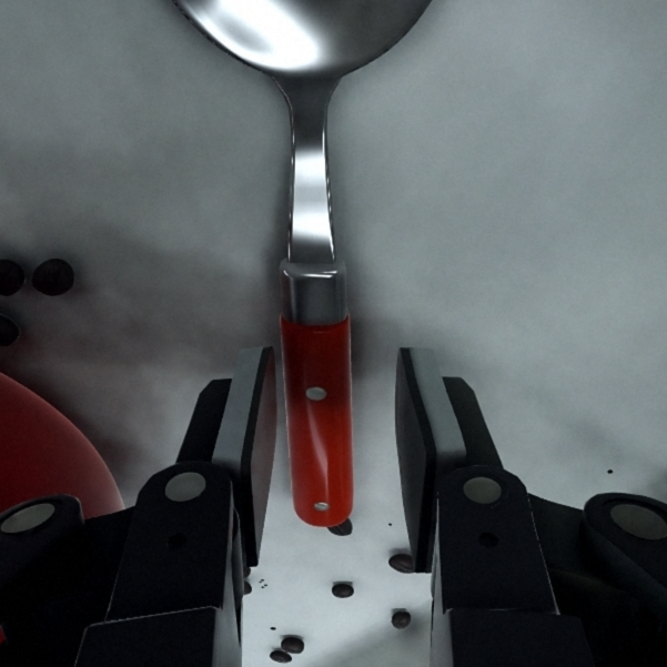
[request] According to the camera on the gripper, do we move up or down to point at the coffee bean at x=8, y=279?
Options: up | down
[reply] up
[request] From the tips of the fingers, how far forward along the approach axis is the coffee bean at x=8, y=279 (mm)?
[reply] 6 mm
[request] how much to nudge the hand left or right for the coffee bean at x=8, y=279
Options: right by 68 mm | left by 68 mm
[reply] left by 68 mm
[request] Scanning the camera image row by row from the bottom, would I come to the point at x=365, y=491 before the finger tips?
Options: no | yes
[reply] yes
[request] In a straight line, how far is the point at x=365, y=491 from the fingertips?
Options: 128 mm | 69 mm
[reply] 69 mm
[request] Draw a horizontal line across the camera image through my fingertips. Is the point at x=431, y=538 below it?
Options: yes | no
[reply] yes
